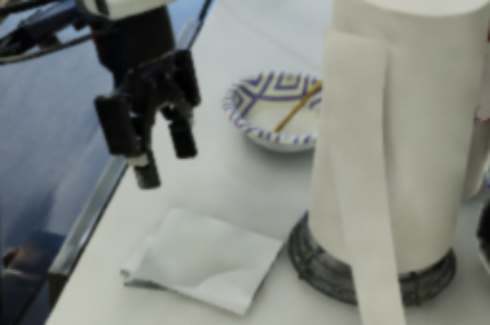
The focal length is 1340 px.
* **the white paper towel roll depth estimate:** 1.22 metres
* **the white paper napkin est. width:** 0.13 metres
